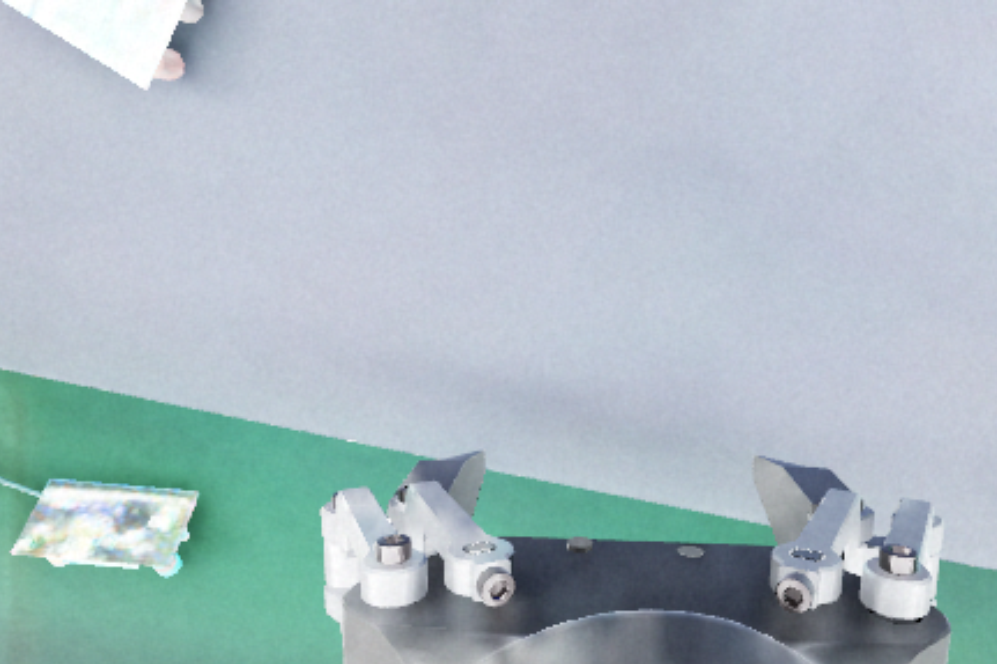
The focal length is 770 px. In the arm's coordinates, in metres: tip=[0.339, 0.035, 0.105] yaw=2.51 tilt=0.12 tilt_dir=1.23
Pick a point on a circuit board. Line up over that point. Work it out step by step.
Circuit board: pixel (133, 512)
Where the gripper would land: (608, 395)
Offset right in the image ≈ -0.193 m
Offset up in the image ≈ -0.057 m
Image right, in the arm's axes = (cos(yaw), sin(yaw)) = (cos(2.51), sin(2.51)) = (-0.807, 0.590)
Image up, in the arm's axes = (-sin(yaw), cos(yaw)) = (-0.590, -0.807)
Move = offset right · image right + offset up · image up = -0.193 · (-0.807, 0.590) + (-0.057) · (-0.590, -0.807) = (0.189, -0.068) m
Goal = tip + move = (0.339, 0.035) + (0.189, -0.068) = (0.528, -0.033) m
Distance to move = √(0.189² + (-0.068)²) = 0.201 m
Already lined up (within 0.02 m)? 0.201 ≥ 0.02, so no
